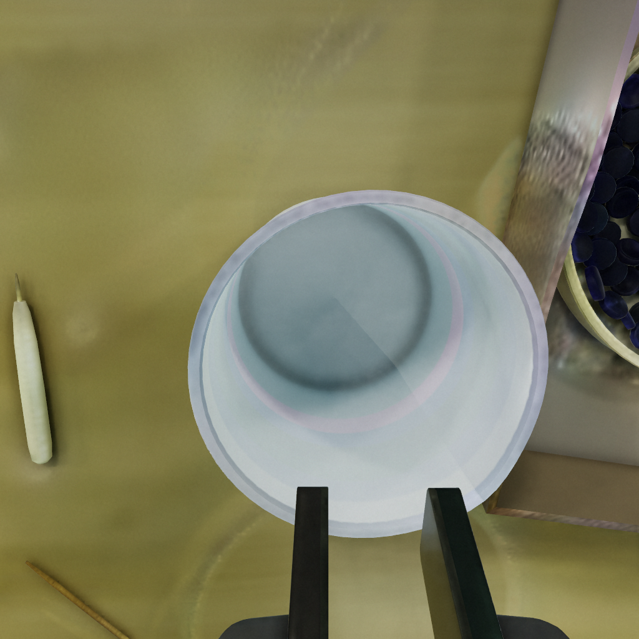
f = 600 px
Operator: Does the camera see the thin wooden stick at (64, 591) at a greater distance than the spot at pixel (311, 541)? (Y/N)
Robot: Y
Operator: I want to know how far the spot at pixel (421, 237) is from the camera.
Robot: 284 millimetres
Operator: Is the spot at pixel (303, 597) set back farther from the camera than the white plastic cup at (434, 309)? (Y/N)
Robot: N
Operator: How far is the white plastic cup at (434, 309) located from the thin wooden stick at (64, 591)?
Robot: 268 millimetres
